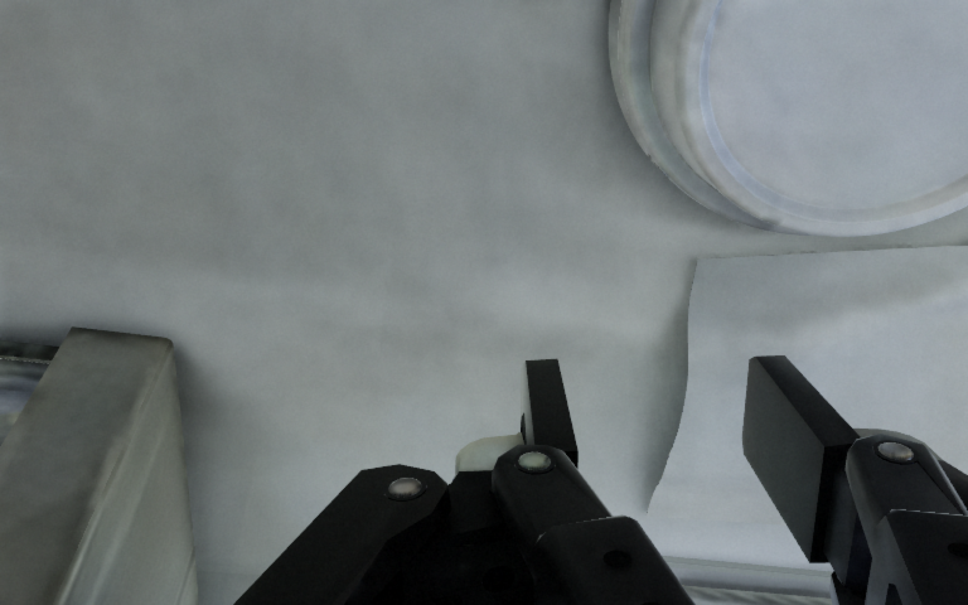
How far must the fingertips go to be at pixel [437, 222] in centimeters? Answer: 5.8 cm.
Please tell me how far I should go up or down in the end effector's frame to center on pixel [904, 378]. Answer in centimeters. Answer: Down by 1.3 cm.
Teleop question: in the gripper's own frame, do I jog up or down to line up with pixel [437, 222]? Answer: Up.
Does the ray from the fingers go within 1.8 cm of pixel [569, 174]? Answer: No.
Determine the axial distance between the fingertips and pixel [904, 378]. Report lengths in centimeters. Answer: 3.8 cm.
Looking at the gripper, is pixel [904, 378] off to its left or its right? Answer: Right.
